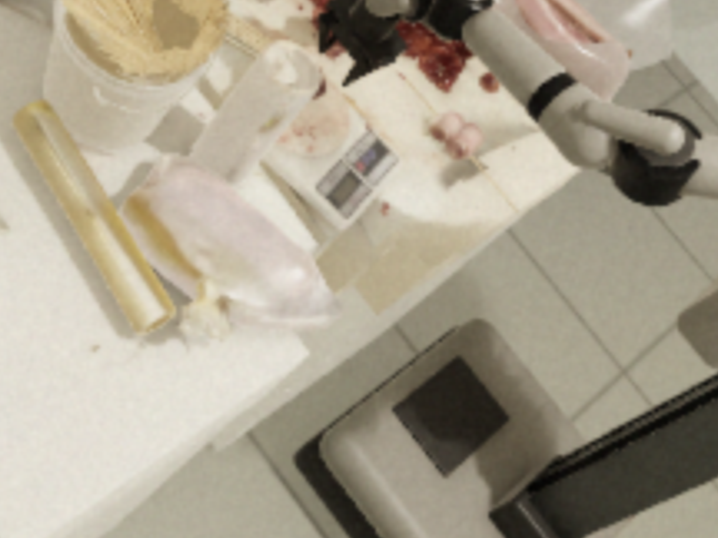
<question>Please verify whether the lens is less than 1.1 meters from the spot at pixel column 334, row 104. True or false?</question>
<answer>False</answer>
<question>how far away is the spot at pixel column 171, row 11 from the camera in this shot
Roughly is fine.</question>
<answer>1.4 meters</answer>
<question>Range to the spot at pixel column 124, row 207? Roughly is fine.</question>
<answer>1.4 meters</answer>
